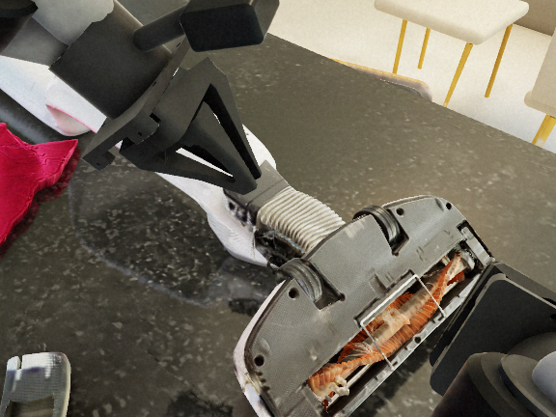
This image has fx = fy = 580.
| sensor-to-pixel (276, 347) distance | 41.1 cm |
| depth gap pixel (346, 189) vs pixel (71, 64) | 33.3 cm |
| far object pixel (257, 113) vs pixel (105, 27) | pixel (257, 113) |
